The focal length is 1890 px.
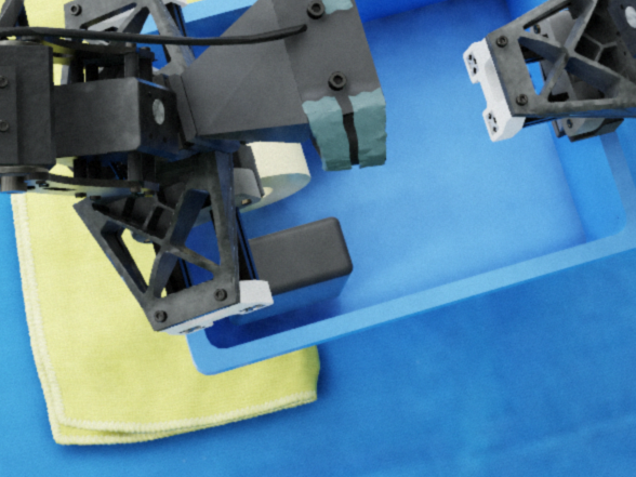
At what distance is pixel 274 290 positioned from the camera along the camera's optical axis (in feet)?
2.98

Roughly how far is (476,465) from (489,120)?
23.5 centimetres

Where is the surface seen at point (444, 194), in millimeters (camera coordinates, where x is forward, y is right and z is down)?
(998, 67, -23)

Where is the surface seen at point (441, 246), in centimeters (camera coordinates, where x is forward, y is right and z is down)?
(99.2, 6.5, 0.4)

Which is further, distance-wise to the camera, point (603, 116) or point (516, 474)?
point (516, 474)

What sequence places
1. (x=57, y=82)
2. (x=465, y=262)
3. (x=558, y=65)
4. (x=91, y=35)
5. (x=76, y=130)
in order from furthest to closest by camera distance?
(x=57, y=82) > (x=465, y=262) > (x=558, y=65) > (x=76, y=130) > (x=91, y=35)

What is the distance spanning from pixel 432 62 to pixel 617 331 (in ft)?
0.62

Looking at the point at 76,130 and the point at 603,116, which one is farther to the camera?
the point at 603,116

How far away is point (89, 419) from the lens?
102.1 cm

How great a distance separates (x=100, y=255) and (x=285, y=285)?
169mm

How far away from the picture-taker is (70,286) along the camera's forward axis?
1.04 metres

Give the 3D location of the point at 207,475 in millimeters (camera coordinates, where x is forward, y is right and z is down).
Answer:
(1029, -60, 129)

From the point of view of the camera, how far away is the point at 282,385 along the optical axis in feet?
3.37

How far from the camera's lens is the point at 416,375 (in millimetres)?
1048

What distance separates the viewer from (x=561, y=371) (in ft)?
3.46

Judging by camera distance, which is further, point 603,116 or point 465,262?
point 465,262

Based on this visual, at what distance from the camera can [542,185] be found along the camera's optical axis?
3.290 feet

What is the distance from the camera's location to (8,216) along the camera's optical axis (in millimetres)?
1052

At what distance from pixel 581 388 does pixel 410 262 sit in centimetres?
13.8

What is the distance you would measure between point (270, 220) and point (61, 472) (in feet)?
0.60

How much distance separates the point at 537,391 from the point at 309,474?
135mm

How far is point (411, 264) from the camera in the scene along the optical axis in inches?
38.91

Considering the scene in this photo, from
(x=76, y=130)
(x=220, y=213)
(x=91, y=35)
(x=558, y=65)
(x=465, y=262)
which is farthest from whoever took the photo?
(x=465, y=262)
